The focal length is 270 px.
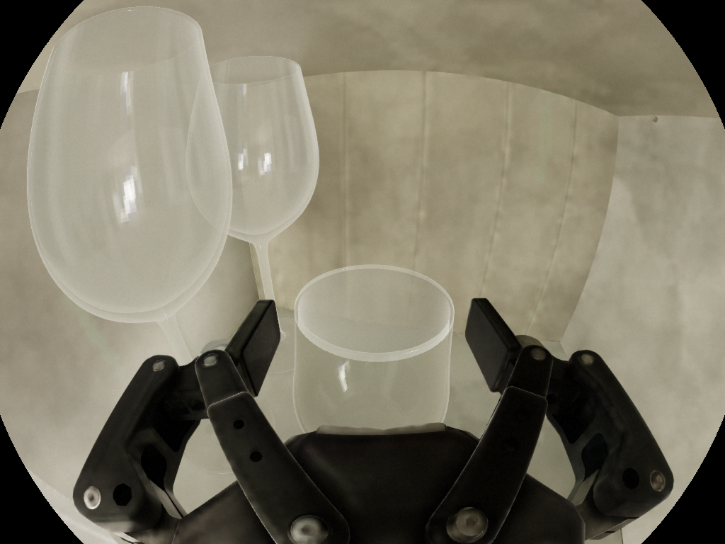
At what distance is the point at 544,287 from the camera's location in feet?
0.696

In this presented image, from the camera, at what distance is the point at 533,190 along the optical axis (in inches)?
7.08

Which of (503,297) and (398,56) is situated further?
(503,297)

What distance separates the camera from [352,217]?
228 millimetres

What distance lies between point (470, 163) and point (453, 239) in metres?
0.065

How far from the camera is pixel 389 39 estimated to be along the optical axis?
105 millimetres

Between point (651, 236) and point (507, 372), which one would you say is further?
point (651, 236)

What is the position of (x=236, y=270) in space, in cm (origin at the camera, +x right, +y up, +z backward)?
(-12.6, 0.2, -24.8)

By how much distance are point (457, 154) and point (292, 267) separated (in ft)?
0.610

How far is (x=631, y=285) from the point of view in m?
0.130

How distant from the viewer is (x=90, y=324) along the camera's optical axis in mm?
98

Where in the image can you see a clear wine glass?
[136, 78]

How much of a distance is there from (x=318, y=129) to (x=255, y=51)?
0.309 feet

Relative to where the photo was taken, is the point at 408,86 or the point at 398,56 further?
the point at 408,86

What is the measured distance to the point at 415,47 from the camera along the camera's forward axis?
4.51 inches

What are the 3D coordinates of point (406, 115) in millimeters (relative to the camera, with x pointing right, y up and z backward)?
(34, 119, -180)

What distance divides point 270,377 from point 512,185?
0.251 m

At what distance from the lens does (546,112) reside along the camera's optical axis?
14.9 cm
